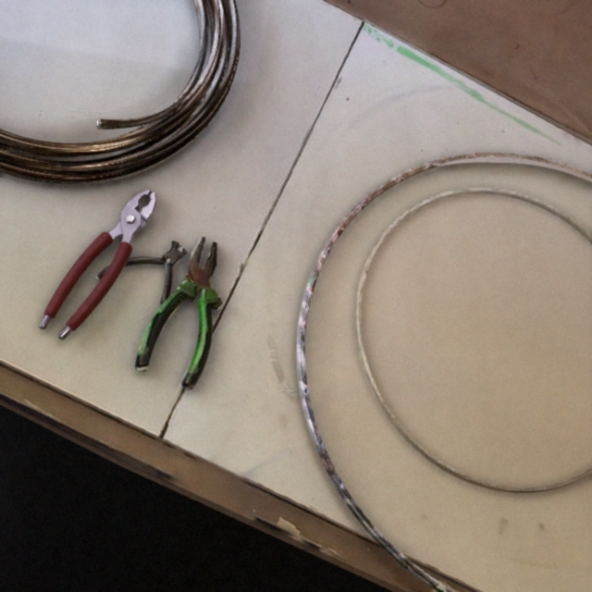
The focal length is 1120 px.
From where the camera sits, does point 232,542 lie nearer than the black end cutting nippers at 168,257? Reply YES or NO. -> NO
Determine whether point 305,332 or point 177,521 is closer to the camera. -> point 305,332
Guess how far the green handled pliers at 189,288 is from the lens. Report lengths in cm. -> 111.8 centimetres
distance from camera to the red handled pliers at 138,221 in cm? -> 112.8 centimetres
